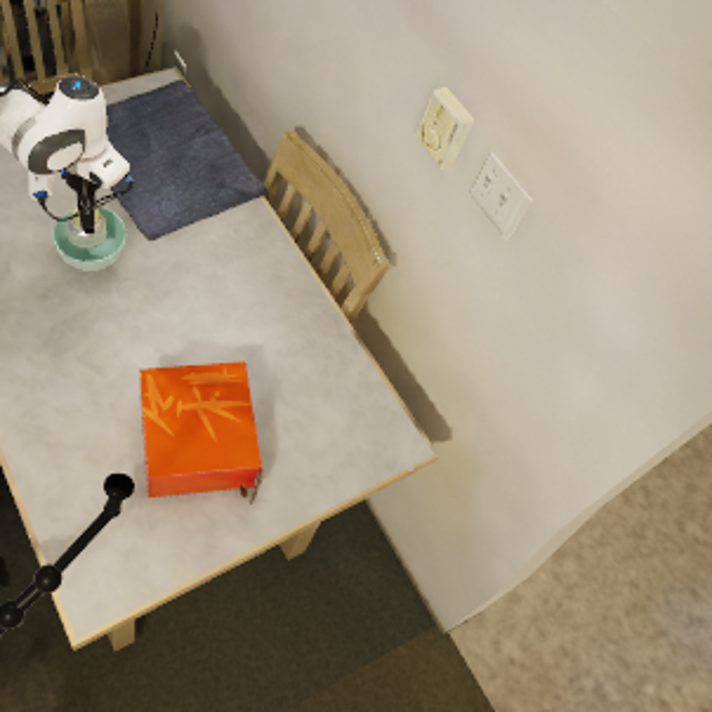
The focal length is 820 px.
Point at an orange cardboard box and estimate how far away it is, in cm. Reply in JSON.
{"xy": [213, 406], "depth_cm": 148.9}
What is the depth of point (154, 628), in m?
2.067
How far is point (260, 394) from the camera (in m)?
1.631
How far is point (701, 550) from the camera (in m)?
2.379
